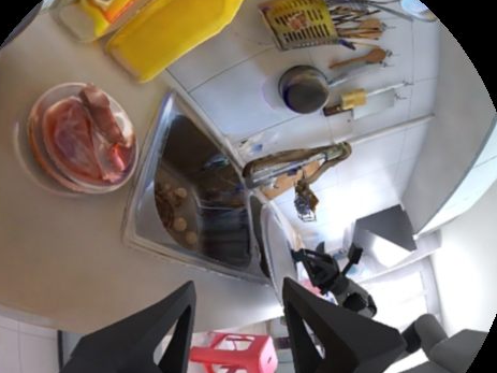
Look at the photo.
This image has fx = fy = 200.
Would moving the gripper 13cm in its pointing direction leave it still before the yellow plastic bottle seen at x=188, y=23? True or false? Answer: True
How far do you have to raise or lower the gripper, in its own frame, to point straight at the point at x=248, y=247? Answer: Down 20.1cm
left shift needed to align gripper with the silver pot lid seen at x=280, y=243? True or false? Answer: False
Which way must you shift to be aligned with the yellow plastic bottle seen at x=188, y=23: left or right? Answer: left
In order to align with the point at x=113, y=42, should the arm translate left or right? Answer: left
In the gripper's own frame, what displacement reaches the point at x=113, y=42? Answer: Left 21.1cm, up 28.7cm, forward 19.4cm
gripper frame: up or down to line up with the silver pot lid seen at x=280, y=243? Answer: Down
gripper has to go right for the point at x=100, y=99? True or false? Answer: False
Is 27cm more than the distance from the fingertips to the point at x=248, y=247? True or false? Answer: False
